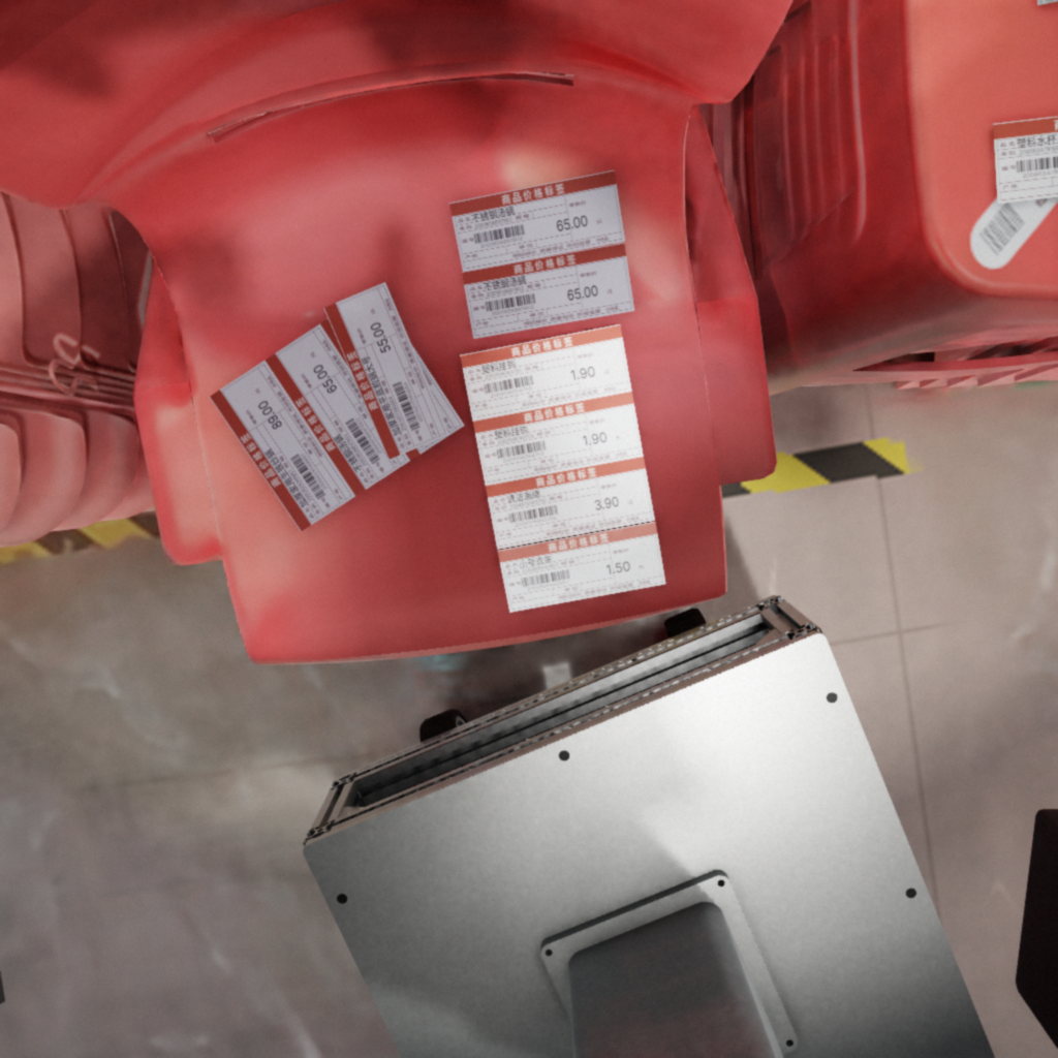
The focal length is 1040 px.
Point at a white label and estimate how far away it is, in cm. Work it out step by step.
Pixel: (299, 471)
Edge pixels: (236, 378), (327, 514)
Span in pixels = sqrt((327 - 236)^2 + (514 - 378)^2) = 164 px
Real span: about 9.3 cm
Depth = focal length * real span / span in pixels = 1040 * 9.3 / 164 = 59.0 cm
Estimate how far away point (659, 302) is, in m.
0.59
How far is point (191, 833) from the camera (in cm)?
139.4
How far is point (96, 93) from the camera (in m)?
0.43
